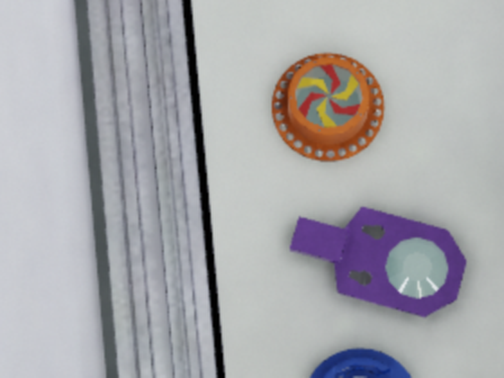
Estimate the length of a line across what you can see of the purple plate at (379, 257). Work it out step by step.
Actual size ≈ 11.9 cm
Opposite edges: (293, 234), (460, 280)
Apparent size = √((460 - 293)² + (280 - 234)²) = 173 px
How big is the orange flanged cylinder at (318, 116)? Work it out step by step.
Actual size ≈ 7.9 cm
Opposite edges: (289, 145), (367, 68)
Apparent size = √((367 - 289)² + (145 - 68)²) = 110 px
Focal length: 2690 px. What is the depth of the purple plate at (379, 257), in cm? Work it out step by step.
Depth = focal length · actual size / apparent size = 2690 · 11.9 / 173 = 185.0 cm
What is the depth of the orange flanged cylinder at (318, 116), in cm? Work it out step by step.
Depth = focal length · actual size / apparent size = 2690 · 7.9 / 110 = 193.2 cm
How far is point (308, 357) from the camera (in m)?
1.860
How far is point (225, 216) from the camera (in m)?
1.894
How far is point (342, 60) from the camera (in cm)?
189.4
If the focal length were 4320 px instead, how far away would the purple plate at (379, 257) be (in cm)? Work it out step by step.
Depth = focal length · actual size / apparent size = 4320 · 11.9 / 173 = 297.2 cm
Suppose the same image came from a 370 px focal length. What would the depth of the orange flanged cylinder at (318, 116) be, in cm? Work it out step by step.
Depth = focal length · actual size / apparent size = 370 · 7.9 / 110 = 26.6 cm
